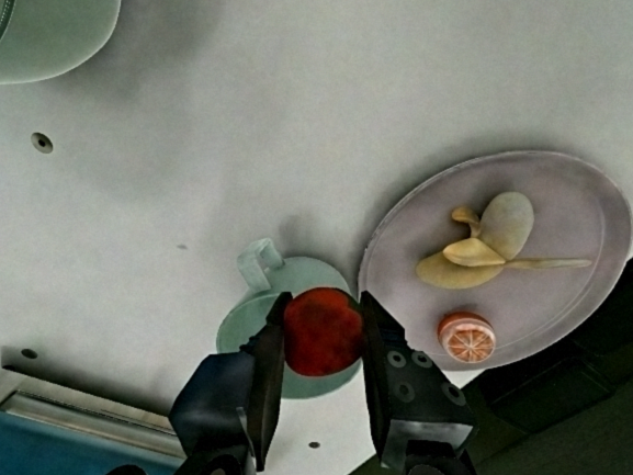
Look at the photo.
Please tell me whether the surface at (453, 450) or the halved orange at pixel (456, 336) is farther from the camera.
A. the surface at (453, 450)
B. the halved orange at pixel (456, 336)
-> B
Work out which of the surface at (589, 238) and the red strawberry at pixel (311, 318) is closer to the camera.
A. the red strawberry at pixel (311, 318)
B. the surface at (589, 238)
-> A
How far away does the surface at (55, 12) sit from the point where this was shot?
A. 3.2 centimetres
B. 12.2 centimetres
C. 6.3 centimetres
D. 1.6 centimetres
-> B
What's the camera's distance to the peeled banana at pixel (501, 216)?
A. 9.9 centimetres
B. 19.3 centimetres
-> B
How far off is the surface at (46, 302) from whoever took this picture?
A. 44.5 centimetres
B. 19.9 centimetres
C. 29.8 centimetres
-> C
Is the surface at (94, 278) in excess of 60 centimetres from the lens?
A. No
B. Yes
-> A
